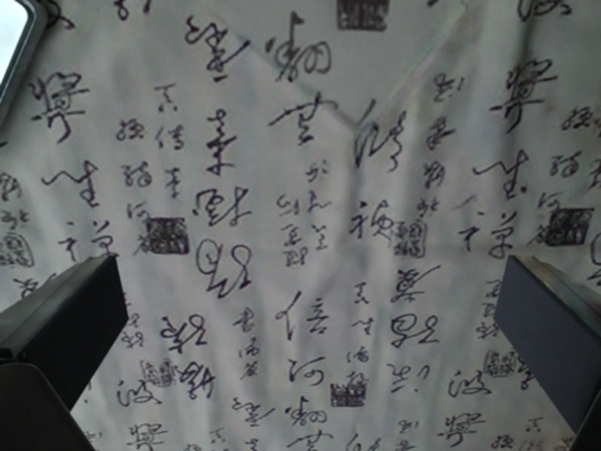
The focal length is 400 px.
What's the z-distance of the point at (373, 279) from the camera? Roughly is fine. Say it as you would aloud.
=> thirteen inches
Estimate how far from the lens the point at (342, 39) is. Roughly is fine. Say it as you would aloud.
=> ten inches
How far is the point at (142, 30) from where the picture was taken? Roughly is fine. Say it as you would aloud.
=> ten inches
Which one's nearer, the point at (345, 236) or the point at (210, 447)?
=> the point at (345, 236)
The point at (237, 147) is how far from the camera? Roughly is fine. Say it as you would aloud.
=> eleven inches
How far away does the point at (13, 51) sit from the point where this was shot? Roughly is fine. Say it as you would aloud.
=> nine inches
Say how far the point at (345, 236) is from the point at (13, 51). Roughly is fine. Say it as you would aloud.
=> nine inches
